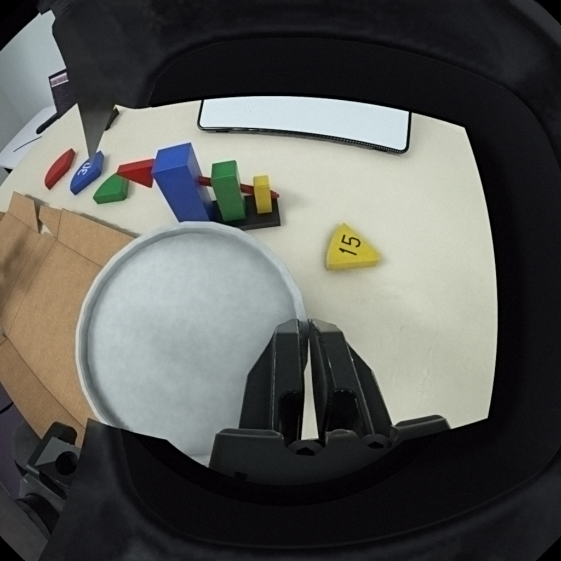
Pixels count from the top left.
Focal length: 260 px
- the tall bar at 173,183 camera depth: 7.4 inches
- the green bar at 232,194 depth value: 8.5 inches
- Euclidean the red slice at 66,163–the red block at 133,173: 12.5 inches
- which farther the red slice at 66,163 vs the green slice at 113,191: the red slice
- sensor-to-blue slice at 87,174 distance: 11.5 inches
- the yellow slice at 350,253 depth: 8.7 inches
- true distance the green bar at 232,194 to the yellow slice at 350,253: 4.5 inches
- nearer of the short bar at 265,202 and the red block at 133,173: the red block
